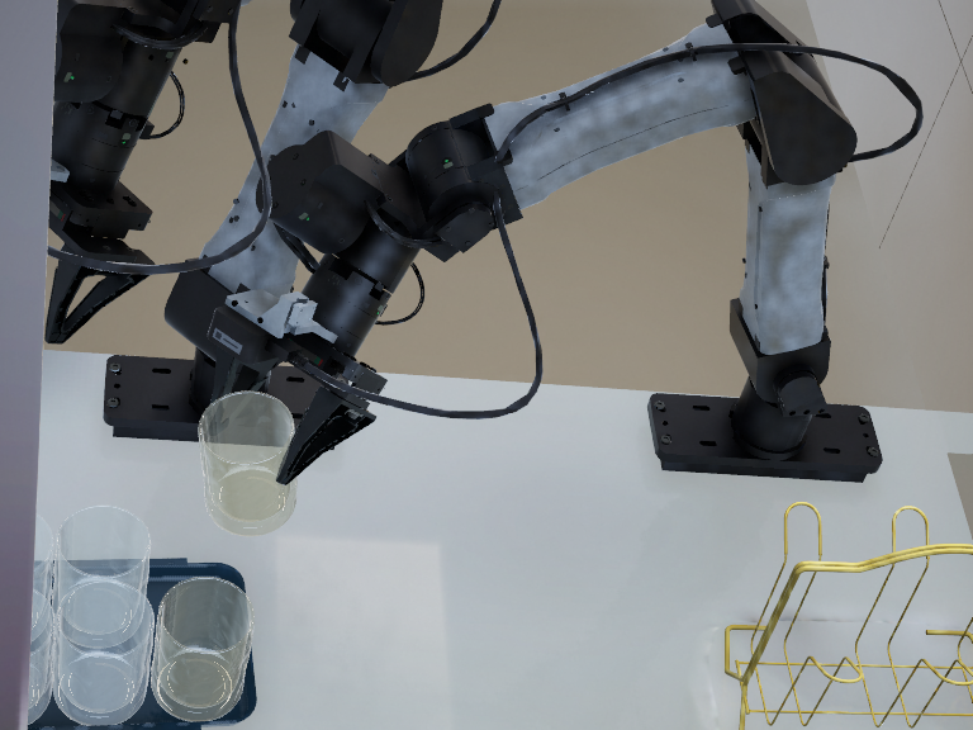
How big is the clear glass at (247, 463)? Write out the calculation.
True size: about 10.7 cm
Endpoints: (243, 391), (253, 537)
Apparent size = sqrt((253 - 243)^2 + (537 - 391)^2) = 146 px
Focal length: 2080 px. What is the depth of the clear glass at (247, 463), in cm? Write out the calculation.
Distance = focal length * true size / apparent size = 2080 * 10.7 / 146 = 152.4 cm
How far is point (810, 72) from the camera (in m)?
1.486
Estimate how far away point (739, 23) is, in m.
1.472
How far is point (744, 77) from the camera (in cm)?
142.1
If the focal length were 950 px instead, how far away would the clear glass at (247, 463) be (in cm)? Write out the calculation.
Distance = focal length * true size / apparent size = 950 * 10.7 / 146 = 69.6 cm
